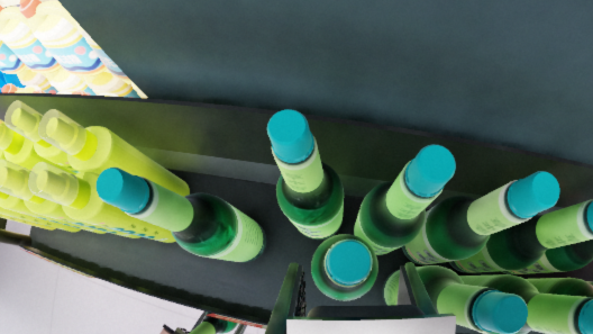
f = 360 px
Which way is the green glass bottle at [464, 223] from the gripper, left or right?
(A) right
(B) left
(A)
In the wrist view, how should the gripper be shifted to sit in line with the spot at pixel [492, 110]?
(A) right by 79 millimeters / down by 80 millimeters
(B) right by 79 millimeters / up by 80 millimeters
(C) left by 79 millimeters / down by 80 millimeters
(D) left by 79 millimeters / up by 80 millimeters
(B)
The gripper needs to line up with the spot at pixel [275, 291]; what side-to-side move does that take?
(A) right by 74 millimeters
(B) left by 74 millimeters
(B)
